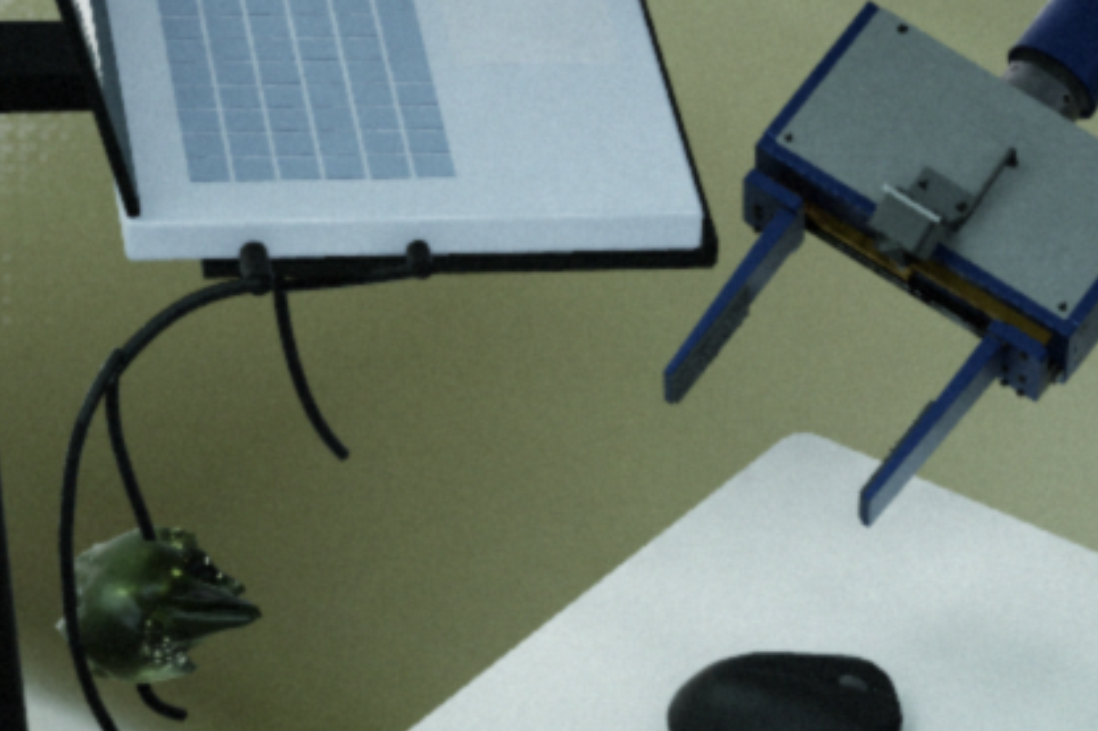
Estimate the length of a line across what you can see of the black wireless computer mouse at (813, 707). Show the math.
Real span ≈ 9.6 cm
Endpoints: (667, 721), (899, 700)
Span in the image = sqrt((899 - 667)^2 + (721 - 700)^2) = 233 px
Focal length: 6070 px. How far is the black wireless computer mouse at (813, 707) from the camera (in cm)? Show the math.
Depth = focal length * real span / span in the image = 6070 * 9.6 / 233 = 250.1 cm
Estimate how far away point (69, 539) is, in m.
2.44
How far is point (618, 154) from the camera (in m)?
2.52
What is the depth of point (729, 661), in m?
2.48
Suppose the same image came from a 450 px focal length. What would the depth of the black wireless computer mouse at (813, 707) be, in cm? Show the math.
Depth = focal length * real span / span in the image = 450 * 9.6 / 233 = 18.5 cm
